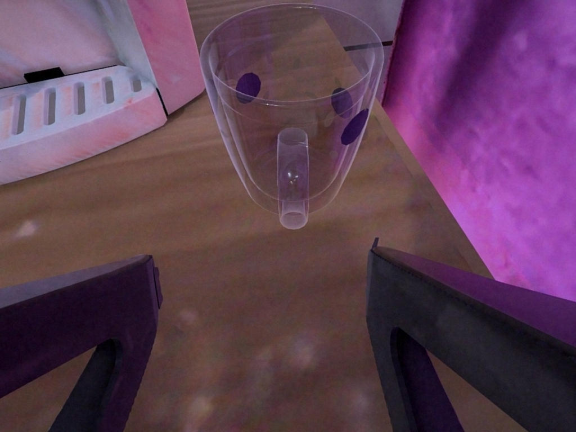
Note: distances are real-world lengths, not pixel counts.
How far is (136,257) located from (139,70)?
194 mm

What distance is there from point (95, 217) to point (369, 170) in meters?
0.161

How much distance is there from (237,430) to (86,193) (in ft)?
0.506

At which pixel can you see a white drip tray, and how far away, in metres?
(62, 122), 0.199 metres

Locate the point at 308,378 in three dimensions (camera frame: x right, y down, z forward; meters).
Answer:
(0.009, 0.069, 0.144)

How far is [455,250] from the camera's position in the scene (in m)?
0.177

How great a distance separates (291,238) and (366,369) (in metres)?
0.072

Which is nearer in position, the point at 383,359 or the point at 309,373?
the point at 383,359

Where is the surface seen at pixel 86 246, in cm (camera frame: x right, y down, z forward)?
(-10.7, 1.6, 18.3)

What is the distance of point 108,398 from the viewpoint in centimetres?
5.4

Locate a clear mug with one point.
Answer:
[290, 77]

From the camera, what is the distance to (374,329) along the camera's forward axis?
6.7 centimetres

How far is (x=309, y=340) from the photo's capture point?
153 mm

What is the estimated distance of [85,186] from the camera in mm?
206

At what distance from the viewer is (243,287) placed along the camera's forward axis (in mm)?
168

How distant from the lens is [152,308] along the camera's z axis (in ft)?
0.229

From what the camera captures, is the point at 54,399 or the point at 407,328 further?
the point at 54,399

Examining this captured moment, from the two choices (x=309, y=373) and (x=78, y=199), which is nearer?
(x=309, y=373)

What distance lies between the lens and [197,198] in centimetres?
19.9
